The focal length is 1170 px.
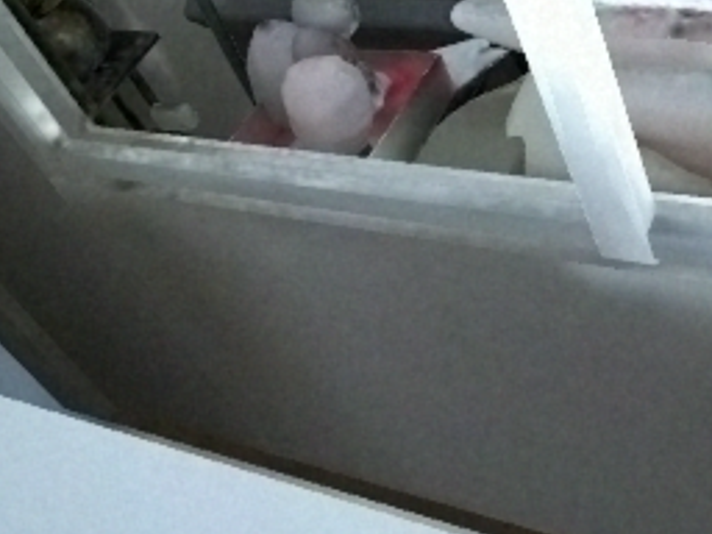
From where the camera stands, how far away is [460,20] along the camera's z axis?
158.4cm

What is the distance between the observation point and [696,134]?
135.7cm

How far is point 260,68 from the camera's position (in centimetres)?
182.6

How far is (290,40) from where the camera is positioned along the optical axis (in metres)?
1.781

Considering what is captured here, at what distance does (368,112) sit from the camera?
167.6 cm

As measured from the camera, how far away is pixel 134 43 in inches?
81.78

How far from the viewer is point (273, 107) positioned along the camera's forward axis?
1.884 meters

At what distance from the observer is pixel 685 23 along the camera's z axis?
4.698ft

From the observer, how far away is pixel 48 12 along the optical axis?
6.609 ft
